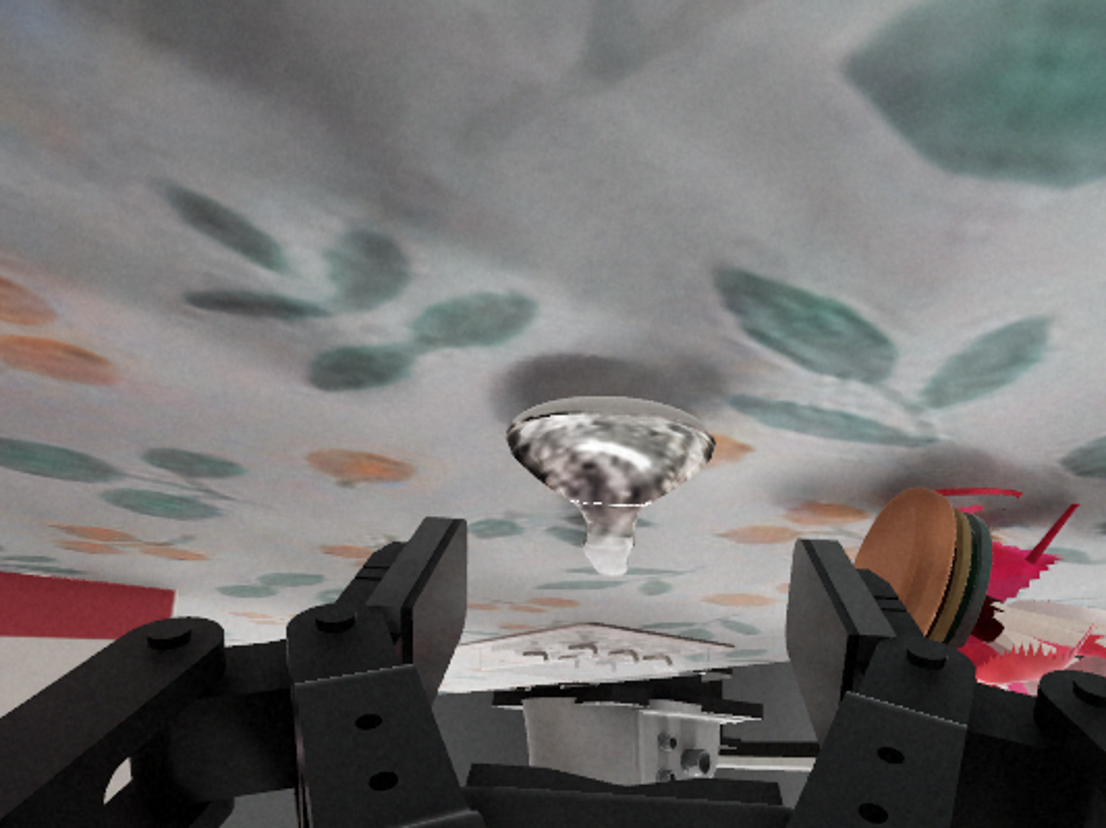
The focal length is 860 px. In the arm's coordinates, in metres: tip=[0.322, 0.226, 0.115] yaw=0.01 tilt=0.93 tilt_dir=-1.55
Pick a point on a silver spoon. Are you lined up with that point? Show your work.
Silver spoon: at (658, 453)
Spot straight below the gripper: (632, 412)
Gap right in the image: about 0.007 m
Gap up in the image: about -0.017 m
Image right, in the arm's axes = (cos(yaw), sin(yaw)) = (cos(0.01), sin(0.01)) = (1.000, 0.010)
Image up, in the arm's axes = (-sin(yaw), cos(yaw)) = (-0.010, 1.000)
Move = gap right * image right + gap up * image up = 0.007 * (1.000, 0.010) + (-0.017) * (-0.010, 1.000) = (0.007, -0.017) m
Goal = tip + move = (0.322, 0.226) + (0.007, -0.017) = (0.329, 0.209) m
Length of the move = sqrt(0.007^2 + (-0.017)^2) = 0.018 m
Lined up (within 0.02 m)? 0.018 < 0.02, so yes
